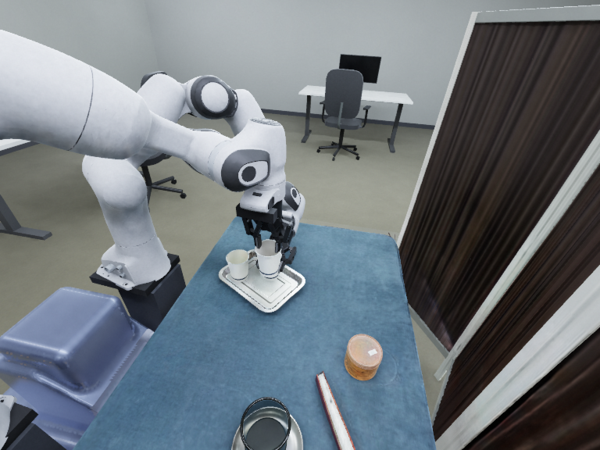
<question>Relative to the camera, is the dark cylindrical container seen at (263, 416) nearer than the paper cup seen at (271, 264)? (yes/no)</question>
<answer>Yes</answer>
<question>Which is further off, the spot at (520, 248) or the spot at (123, 189)?</question>
<answer>spot at (520, 248)</answer>
<question>Depth comparison between the spot at (438, 287) and the spot at (466, 72): which is farther?</question>
<answer>spot at (438, 287)</answer>
<question>Does the spot at (565, 255) appear deeper in the image than the spot at (15, 69)? (yes/no)</question>
<answer>Yes</answer>
<question>the camera and the spot at (232, 182) more than 1000 mm apart? (yes/no)</question>
<answer>No</answer>
<question>Next, the distance between the paper cup seen at (271, 264) and the dark cylindrical container seen at (263, 416). Report lengths in millimeters.</question>
<answer>345</answer>
